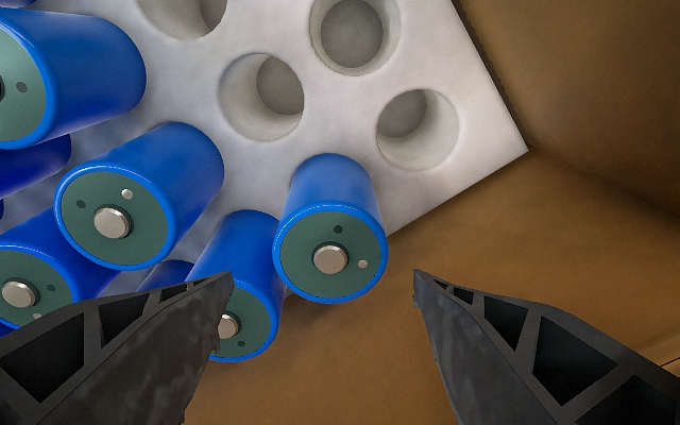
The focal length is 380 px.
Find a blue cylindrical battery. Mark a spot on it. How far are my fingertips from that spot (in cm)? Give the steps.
Where the fingertips would meet: at (324, 299), depth ≈ 10.6 cm
Blue cylindrical battery: at (323, 201), depth ≈ 12.4 cm
Ahead = object depth - fingertip depth = 12.4 - 10.6 = 1.8 cm
Right of the fingertips ≈ -0.1 cm
Down from the fingertips ≈ -2.8 cm
Straight-line distance = √(ahead² + right² + down²) = √(1.8² + (-0.1)² + (-2.8)²) = 3.3 cm
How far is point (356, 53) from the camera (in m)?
0.231
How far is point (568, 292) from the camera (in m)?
0.103
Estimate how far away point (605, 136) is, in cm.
11.1
